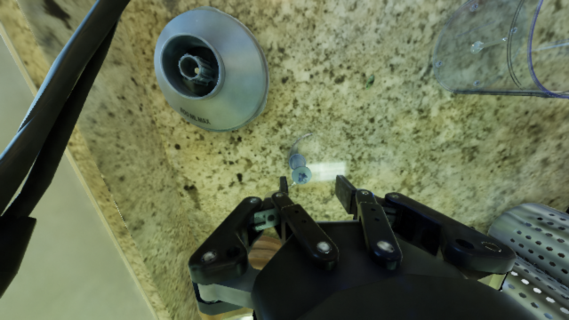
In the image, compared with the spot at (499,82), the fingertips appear lower.
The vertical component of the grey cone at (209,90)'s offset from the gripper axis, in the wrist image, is 9.4 cm up.
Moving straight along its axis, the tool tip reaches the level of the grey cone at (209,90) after 4.5 cm.
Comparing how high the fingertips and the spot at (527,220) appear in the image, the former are higher.
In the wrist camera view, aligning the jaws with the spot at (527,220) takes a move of 40.8 cm right and 11.4 cm down.
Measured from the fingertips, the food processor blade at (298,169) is 5.2 cm away.
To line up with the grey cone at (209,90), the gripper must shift left.
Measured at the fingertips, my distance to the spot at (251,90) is 12.6 cm.
